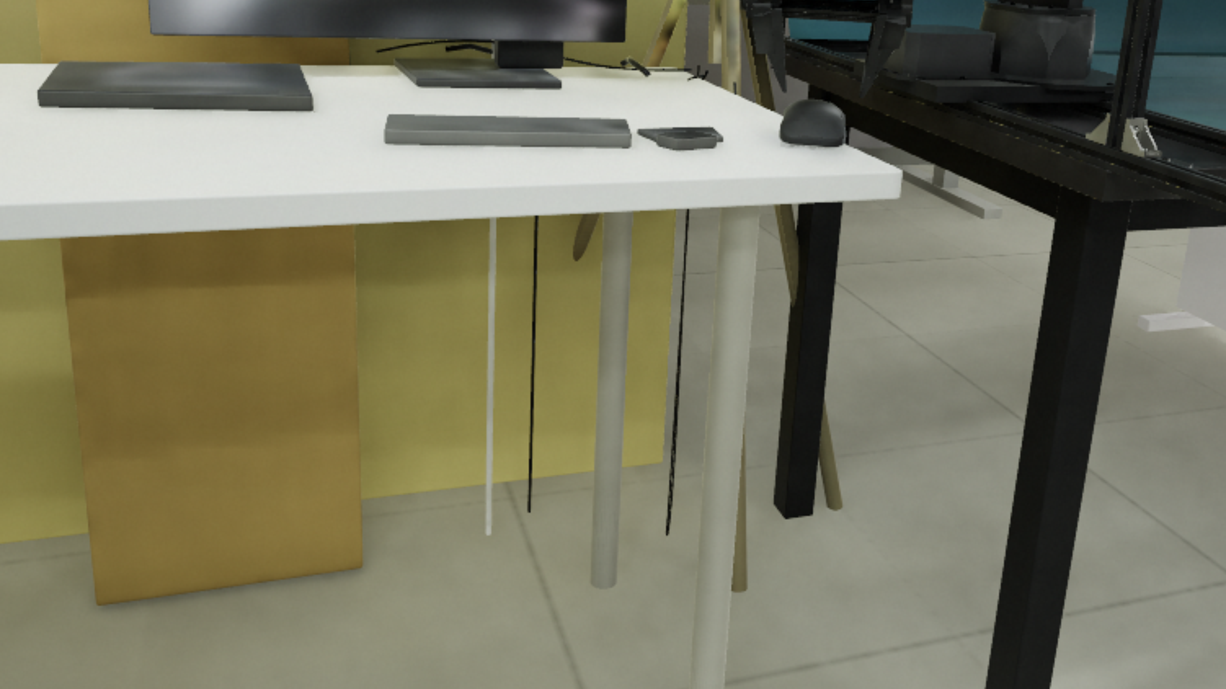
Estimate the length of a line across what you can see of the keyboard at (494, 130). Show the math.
True size ~ 21.4 cm
Endpoints: (383, 129), (631, 133)
Size in the image = sqrt((631 - 383)**2 + (133 - 129)**2) = 248 px
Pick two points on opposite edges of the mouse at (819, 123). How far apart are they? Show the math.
True size ~ 6.3 cm
Endpoints: (780, 123), (845, 123)
Size in the image = 845 - 780 = 65 px
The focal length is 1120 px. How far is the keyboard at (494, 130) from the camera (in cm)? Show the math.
Depth = focal length * true size / size in the image = 1120 * 21.4 / 248 = 96.6 cm
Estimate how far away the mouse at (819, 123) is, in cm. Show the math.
Depth = focal length * true size / size in the image = 1120 * 6.3 / 65 = 108.6 cm
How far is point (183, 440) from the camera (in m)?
1.426
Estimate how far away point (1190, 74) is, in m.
1.621
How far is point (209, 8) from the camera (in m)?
1.194
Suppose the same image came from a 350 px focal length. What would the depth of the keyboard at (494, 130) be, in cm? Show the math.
Depth = focal length * true size / size in the image = 350 * 21.4 / 248 = 30.2 cm
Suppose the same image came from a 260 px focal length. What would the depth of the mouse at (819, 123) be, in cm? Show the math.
Depth = focal length * true size / size in the image = 260 * 6.3 / 65 = 25.2 cm
